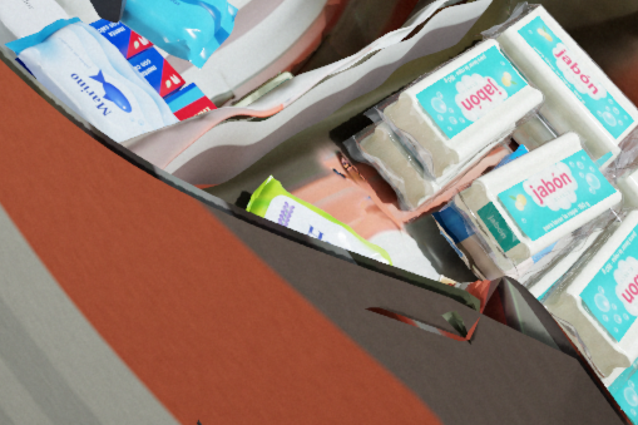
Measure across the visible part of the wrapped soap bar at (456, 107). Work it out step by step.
Actual span ~ 5.9 cm
Endpoints: (430, 72), (486, 146)
Span in the image = sqrt((486 - 430)**2 + (146 - 72)**2) = 93 px
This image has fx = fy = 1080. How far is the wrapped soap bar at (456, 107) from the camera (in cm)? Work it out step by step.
Distance from the camera = focal length * actual span / span in the image = 1080 * 5.9 / 93 = 68.5 cm
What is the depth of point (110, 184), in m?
0.286
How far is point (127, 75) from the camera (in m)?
0.693
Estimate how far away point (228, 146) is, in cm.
60.3
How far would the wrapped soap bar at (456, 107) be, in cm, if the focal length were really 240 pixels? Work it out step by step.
Distance from the camera = focal length * actual span / span in the image = 240 * 5.9 / 93 = 15.2 cm
